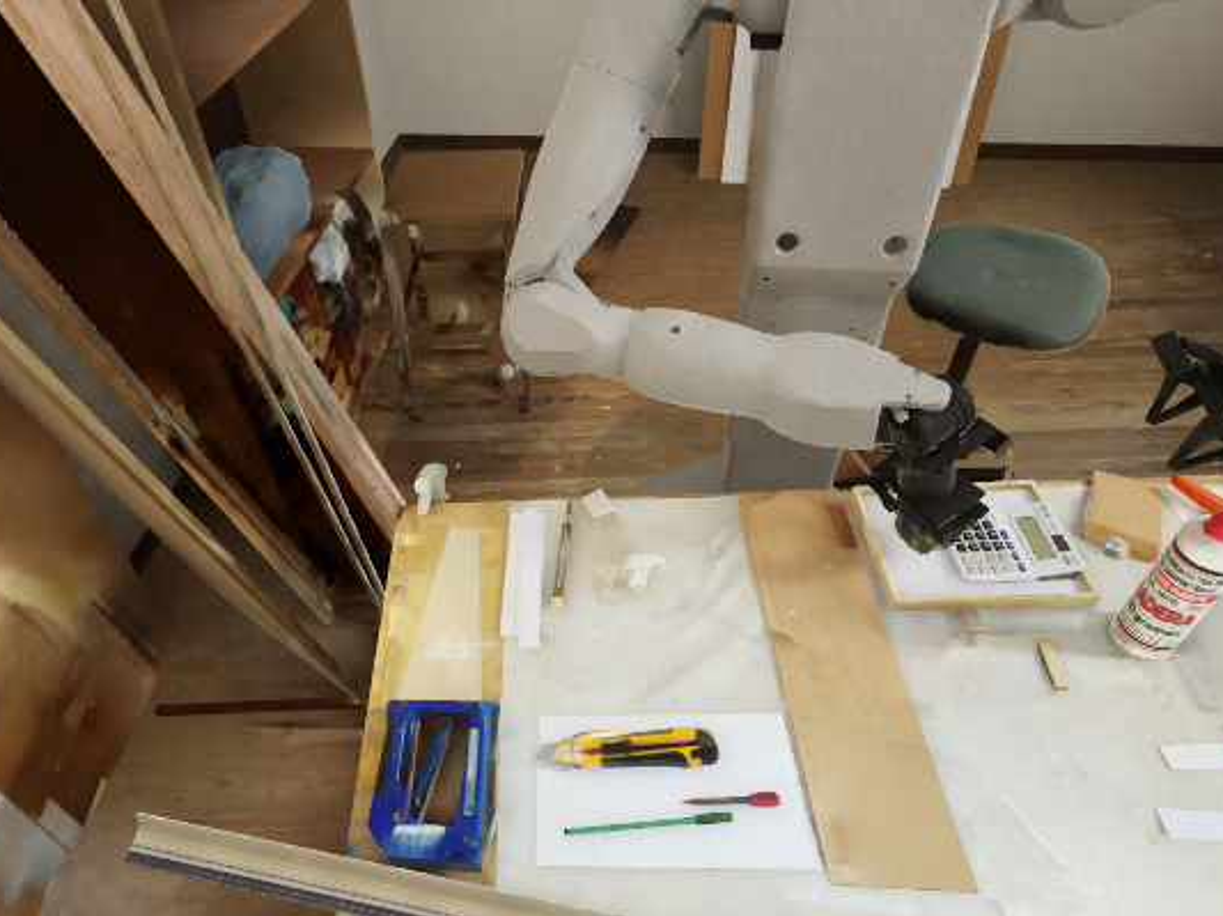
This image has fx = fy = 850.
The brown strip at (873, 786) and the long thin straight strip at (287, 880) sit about 592 millimeters from each other.
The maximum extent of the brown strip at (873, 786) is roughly 496 millimeters.
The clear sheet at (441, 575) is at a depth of 1089 millimeters.
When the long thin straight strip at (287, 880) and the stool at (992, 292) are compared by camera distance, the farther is the stool.
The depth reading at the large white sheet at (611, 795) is 869 millimeters.
